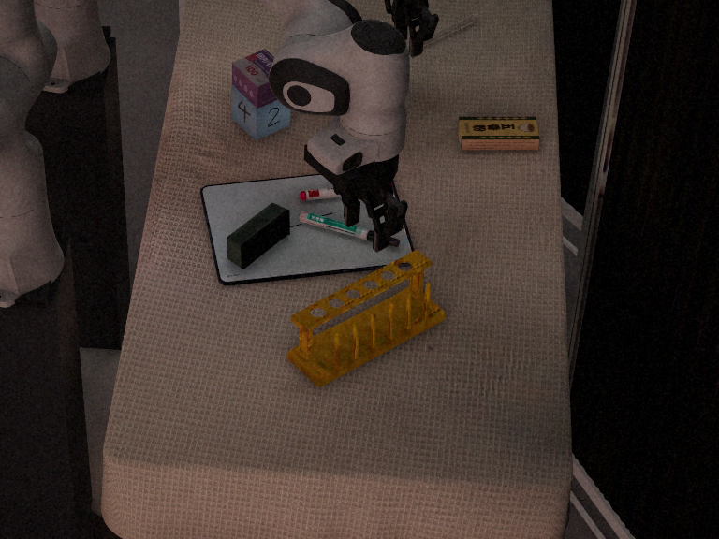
Find the distance between the light blue cube near (268, 114) and the camera.
~3.14 m.
What's the distance to the yellow test tube rack near (371, 342) from the camera position?
~2.81 m.
Depth of the eraser near (242, 243) from the viewer?
~2.91 m.
From this vantage point, how far off is the clear thin tube near (472, 20)?
~3.40 m.
How far off is the point at (24, 53) from whoever took this picture?
~2.67 m.
Where along the depth axis is the point at (239, 455), counting from the camera?
~2.68 m.
